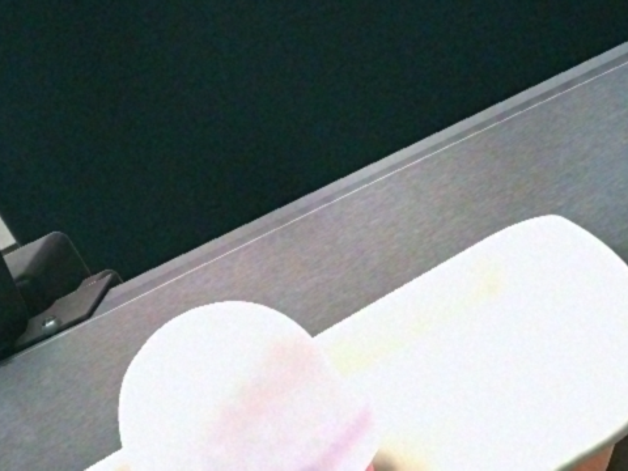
**Depth to the point at (237, 156), please.**
Roughly 1220 mm

**Which is farther from the spot the photo was taken from, the point at (459, 330) or the point at (338, 43)?**
The point at (338, 43)

**Answer this for the image: the point at (11, 29) closer to the camera than the point at (588, 377)?**
No

